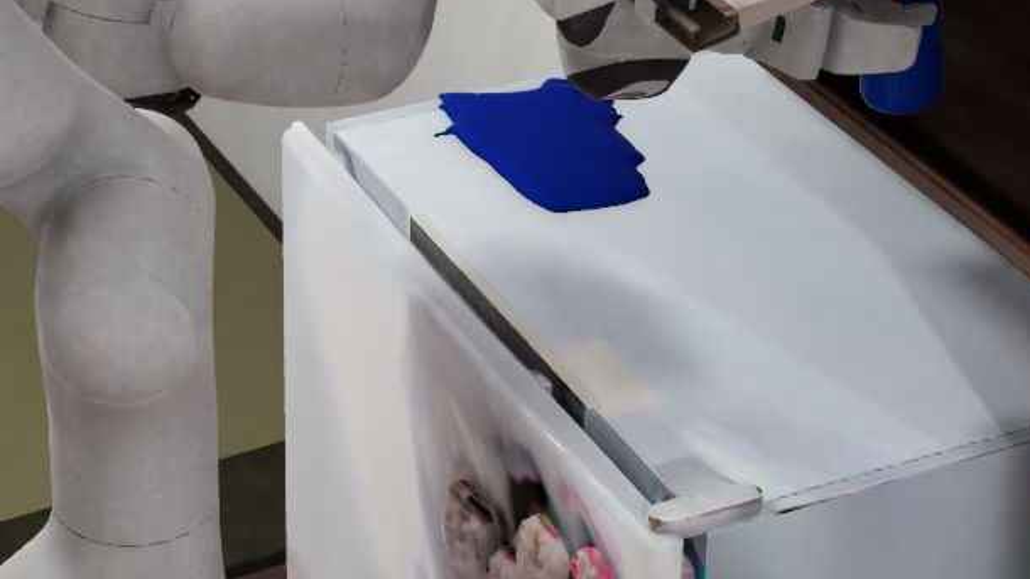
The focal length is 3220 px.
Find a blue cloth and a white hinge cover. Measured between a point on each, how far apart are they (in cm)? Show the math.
Blue cloth: pixel (532, 132), depth: about 292.1 cm
White hinge cover: pixel (745, 507), depth: about 241.4 cm
Gap in the image plane: about 32.7 cm
Depth gap = 292.1 - 241.4 = 50.7 cm
Total distance = sqrt(gap in the image plane^2 + depth gap^2) = sqrt(32.7^2 + 50.7^2) = 60.3 cm
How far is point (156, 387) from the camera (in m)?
1.985
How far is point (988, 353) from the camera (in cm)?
264.3
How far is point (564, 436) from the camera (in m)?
2.497
